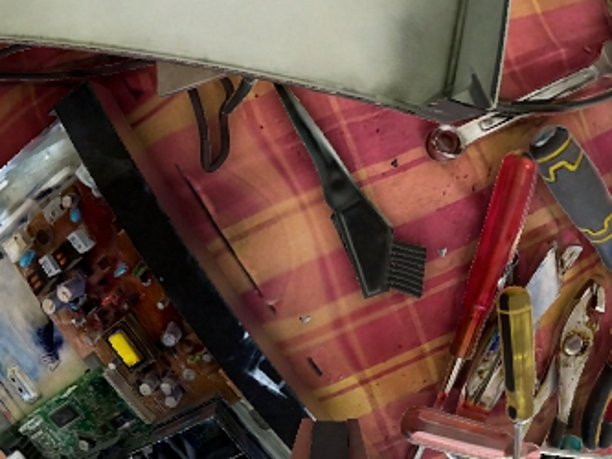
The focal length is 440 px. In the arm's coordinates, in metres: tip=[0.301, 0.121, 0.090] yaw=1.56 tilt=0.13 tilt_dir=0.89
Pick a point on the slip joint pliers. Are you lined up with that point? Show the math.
Slip joint pliers: pixel (568, 364)
Spot straight below the gripper: (314, 347)
Error right in the image ≈ 0.179 m
Error up in the image ≈ -0.026 m
Image right, in the arm's axes = (cos(yaw), sin(yaw)) = (cos(1.56), sin(1.56)) = (0.011, 1.000)
Image up, in the arm's axes = (-sin(yaw), cos(yaw)) = (-1.000, 0.011)
Move = error right * image right + error up * image up = 0.179 * (0.011, 1.000) + (-0.026) * (-1.000, 0.011) = (0.028, 0.179) m
Target = tip + move = (0.301, 0.121) + (0.028, 0.179) = (0.329, 0.300) m
Distance to move = sqrt(0.028^2 + 0.179^2) = 0.181 m
Lined up (within 0.02 m)? 0.181 >= 0.02, so no
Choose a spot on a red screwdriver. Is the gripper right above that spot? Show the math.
Red screwdriver: pixel (500, 254)
Spot straight below the gripper: (314, 347)
Error right in the image ≈ 0.107 m
Error up in the image ≈ 0.060 m
Image right, in the arm's axes = (cos(yaw), sin(yaw)) = (cos(1.56), sin(1.56)) = (0.011, 1.000)
Image up, in the arm's axes = (-sin(yaw), cos(yaw)) = (-1.000, 0.011)
Move = error right * image right + error up * image up = 0.107 * (0.011, 1.000) + 0.060 * (-1.000, 0.011) = (-0.059, 0.108) m
Target = tip + move = (0.301, 0.121) + (-0.059, 0.108) = (0.242, 0.229) m
Distance to move = sqrt((-0.059)^2 + 0.108^2) = 0.123 m
Lined up (within 0.02 m)? 0.123 >= 0.02, so no
